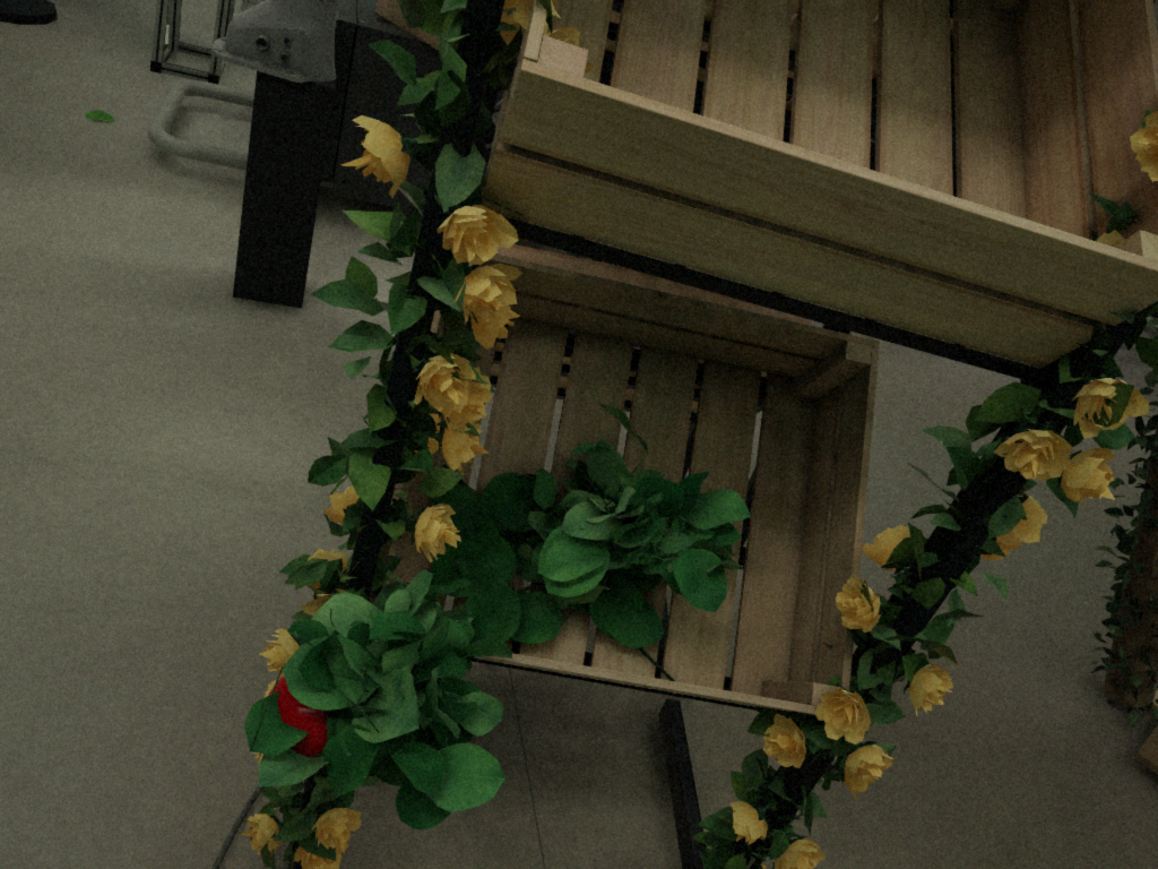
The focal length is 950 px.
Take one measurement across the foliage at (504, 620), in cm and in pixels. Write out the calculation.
True size ~ 45.5 cm
Endpoints: (259, 779), (702, 493)
Size in pixels = sqrt((702 - 259)**2 + (779 - 493)**2) = 527 px
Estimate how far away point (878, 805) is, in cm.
133.7
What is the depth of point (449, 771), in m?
0.696
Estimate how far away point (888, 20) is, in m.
0.806
